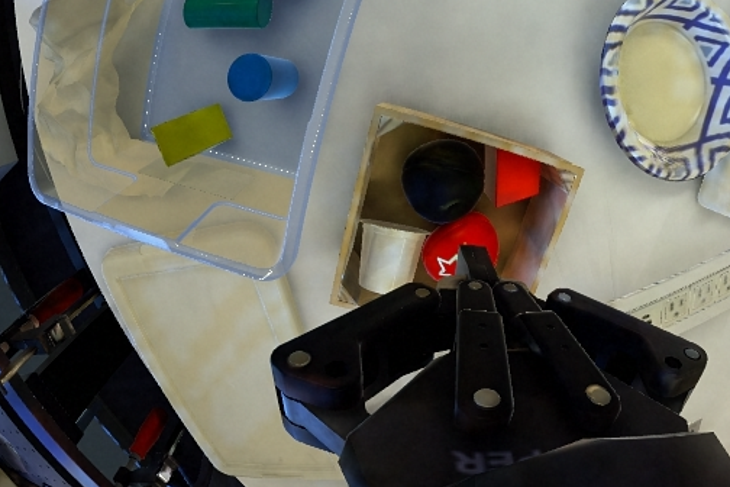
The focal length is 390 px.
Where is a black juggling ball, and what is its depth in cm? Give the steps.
Location: (446, 165)
Endpoints: (425, 143), (462, 217)
Apparent size = √((462 − 425)² + (217 − 143)²) = 83 px
True size ≈ 5.2 cm
Distance from the camera = focal length × true size / apparent size = 390 × 5.2 / 83 = 24.4 cm
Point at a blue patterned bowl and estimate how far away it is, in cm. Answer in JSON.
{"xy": [677, 106], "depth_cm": 25.9}
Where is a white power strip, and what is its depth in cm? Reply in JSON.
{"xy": [661, 300], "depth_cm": 32.6}
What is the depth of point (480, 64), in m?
0.254
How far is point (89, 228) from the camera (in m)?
0.295
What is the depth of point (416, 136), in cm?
27.0
